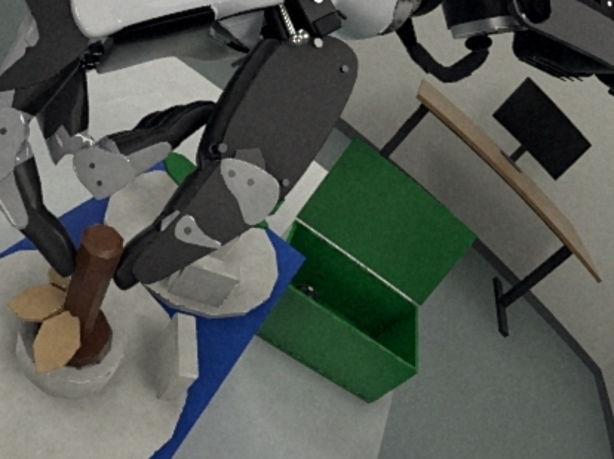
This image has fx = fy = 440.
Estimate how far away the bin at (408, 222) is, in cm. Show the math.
Real size: about 20.7 cm
Edge pixels: (309, 368), (421, 188)
Apparent size = sqrt((421 - 309)^2 + (368 - 188)^2) = 212 px
Distance = focal length * real size / apparent size = 440 * 20.7 / 212 = 43.0 cm
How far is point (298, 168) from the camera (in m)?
0.139
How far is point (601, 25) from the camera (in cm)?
15.7
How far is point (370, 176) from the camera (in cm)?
41.3
